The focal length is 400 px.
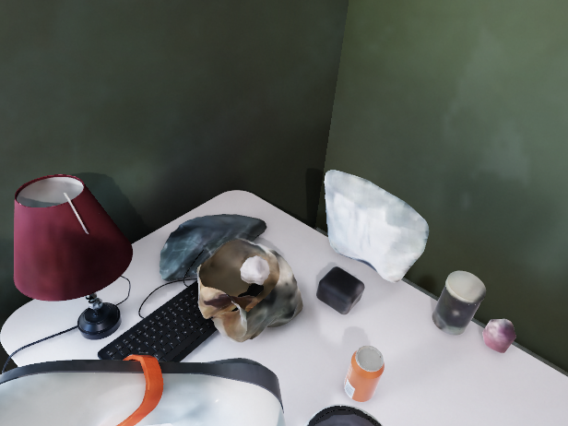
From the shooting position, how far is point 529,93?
1.225 m

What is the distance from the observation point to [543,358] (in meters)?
1.631

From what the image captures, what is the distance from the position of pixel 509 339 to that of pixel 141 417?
845mm

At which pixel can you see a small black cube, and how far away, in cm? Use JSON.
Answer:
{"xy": [336, 284], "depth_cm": 96.9}

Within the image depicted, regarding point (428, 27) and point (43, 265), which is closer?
point (43, 265)

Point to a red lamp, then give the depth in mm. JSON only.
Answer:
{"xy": [45, 266], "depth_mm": 707}

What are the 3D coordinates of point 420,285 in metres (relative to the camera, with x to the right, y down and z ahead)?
(0.660, 0.349, 1.894)

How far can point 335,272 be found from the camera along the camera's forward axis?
99.8 cm

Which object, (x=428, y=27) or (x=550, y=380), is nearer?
(x=550, y=380)

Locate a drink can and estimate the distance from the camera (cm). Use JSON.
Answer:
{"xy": [360, 385], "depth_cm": 77.5}

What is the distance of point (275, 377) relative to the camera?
1.320 ft

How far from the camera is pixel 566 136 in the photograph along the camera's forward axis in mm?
1211

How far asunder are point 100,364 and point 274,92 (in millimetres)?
1225

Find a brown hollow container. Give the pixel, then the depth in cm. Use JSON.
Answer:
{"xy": [237, 264], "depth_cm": 102.8}

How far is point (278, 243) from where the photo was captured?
3.848 feet

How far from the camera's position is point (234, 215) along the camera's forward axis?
1.243 metres

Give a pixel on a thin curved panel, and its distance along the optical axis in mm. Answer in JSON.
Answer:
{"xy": [382, 236], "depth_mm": 949}

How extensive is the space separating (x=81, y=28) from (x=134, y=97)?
0.624ft

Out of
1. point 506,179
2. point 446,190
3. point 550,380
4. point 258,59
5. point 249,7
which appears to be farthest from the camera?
point 446,190

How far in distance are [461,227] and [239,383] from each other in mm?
1458

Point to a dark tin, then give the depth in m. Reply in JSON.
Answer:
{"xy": [451, 313], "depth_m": 0.919}

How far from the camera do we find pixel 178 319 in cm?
93.2

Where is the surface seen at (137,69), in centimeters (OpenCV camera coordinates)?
(-34.2, -33.7, 96.5)
